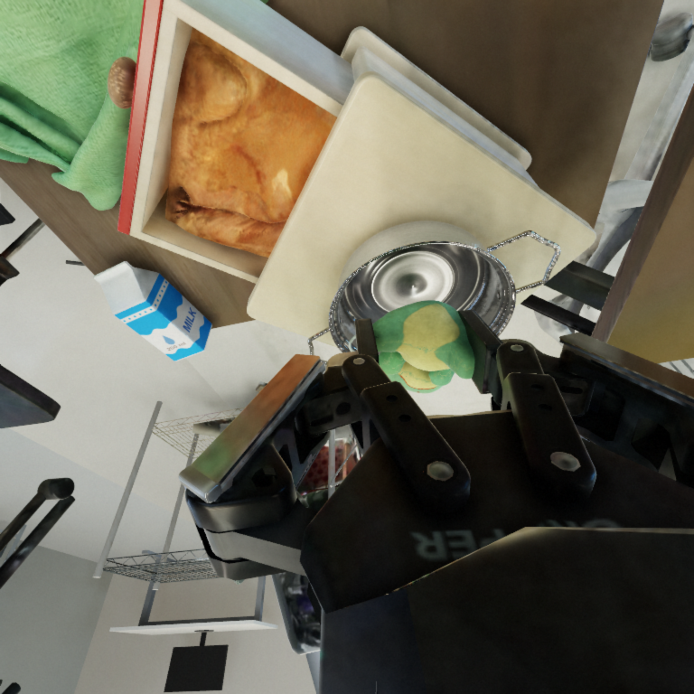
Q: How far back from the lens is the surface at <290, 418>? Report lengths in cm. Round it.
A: 11 cm
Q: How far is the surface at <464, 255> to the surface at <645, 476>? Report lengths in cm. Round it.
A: 15 cm
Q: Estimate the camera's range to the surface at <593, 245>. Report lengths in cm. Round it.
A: 117 cm
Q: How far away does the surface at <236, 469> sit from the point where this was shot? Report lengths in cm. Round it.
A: 8 cm
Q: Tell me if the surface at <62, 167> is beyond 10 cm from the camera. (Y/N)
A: Y
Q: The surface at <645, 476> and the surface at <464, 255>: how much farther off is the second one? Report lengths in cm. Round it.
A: 13 cm
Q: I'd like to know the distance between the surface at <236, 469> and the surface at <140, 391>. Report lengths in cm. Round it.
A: 193 cm
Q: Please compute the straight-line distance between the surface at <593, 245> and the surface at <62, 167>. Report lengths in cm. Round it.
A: 135 cm
